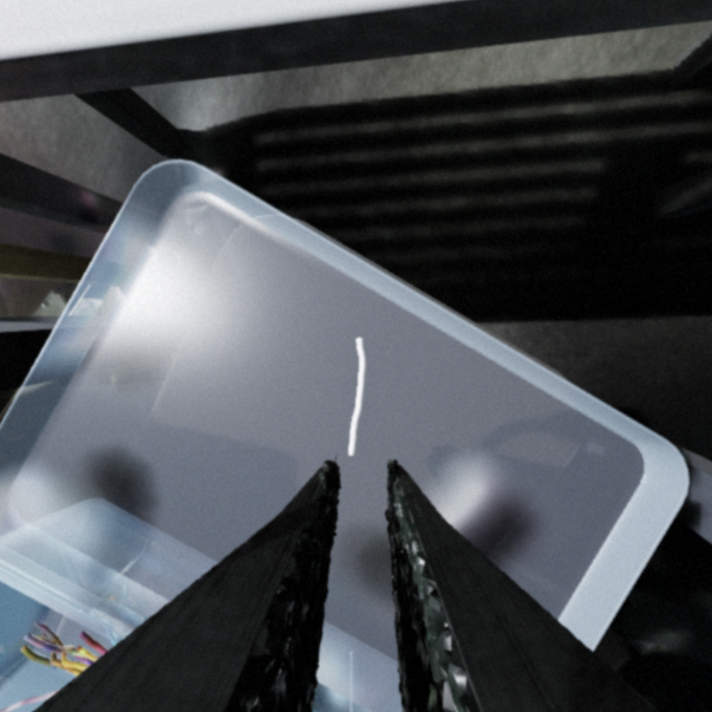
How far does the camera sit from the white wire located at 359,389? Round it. Roughly 5 in
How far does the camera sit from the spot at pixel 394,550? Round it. Roughly 3 in
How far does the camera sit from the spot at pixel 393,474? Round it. Roughly 3 in
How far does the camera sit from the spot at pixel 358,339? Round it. Roughly 5 in
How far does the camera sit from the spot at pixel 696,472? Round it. Roughly 8 in
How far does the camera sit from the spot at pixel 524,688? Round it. Roughly 1 in
